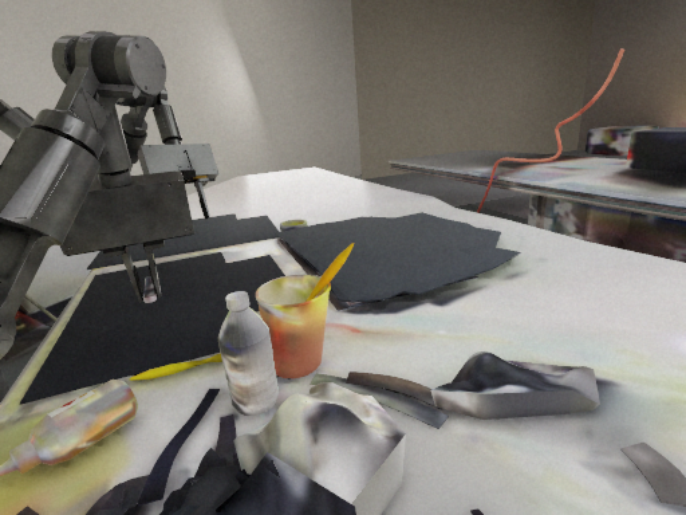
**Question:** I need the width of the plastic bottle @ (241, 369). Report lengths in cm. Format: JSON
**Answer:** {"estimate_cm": 6}

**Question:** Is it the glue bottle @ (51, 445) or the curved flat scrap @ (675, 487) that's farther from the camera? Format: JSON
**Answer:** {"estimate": "glue bottle"}

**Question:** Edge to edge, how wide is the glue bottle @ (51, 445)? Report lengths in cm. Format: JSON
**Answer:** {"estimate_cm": 6}

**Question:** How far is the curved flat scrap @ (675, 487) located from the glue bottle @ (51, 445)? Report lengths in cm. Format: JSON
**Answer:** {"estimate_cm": 68}

